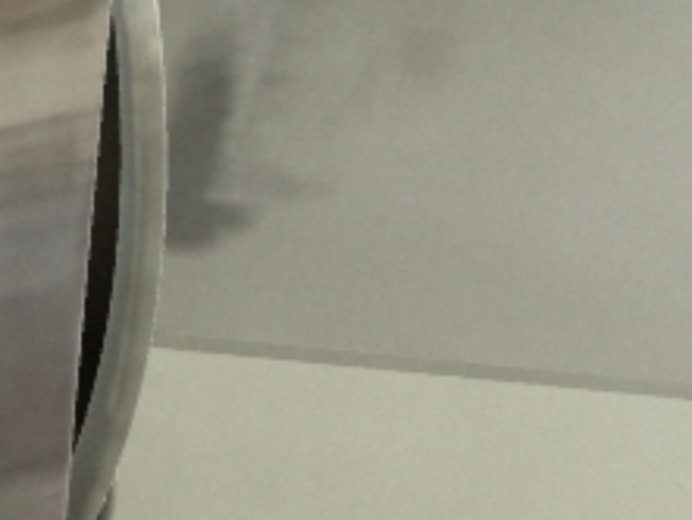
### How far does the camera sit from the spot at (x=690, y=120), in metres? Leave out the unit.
2.84

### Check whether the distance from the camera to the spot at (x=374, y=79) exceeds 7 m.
No

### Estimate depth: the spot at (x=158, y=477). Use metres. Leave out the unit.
2.72

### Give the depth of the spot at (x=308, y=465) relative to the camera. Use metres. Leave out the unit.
2.70

